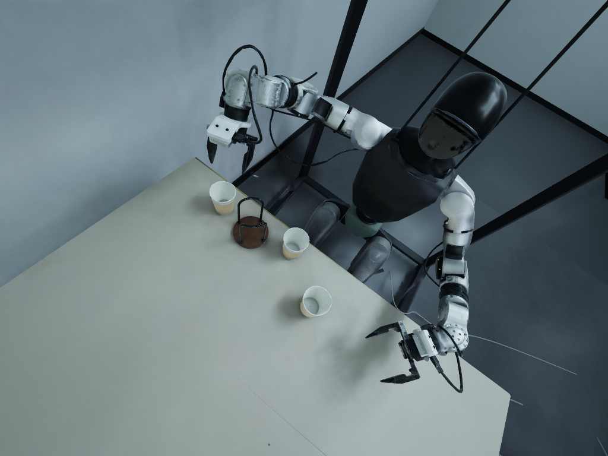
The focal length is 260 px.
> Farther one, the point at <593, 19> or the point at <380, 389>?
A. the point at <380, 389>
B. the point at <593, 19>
A. the point at <380, 389>
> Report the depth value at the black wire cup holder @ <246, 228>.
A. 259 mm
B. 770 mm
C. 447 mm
B. 770 mm
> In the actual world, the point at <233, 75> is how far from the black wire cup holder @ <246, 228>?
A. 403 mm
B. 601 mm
A. 403 mm
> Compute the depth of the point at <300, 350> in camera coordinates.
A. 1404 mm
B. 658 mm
B. 658 mm
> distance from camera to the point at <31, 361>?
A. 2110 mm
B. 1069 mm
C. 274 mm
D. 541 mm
D. 541 mm
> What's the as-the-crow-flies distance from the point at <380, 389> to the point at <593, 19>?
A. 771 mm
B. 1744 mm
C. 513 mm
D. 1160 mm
A. 771 mm
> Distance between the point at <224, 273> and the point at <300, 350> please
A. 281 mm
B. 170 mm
A. 281 mm
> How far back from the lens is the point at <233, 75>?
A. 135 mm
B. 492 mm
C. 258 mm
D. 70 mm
B. 492 mm
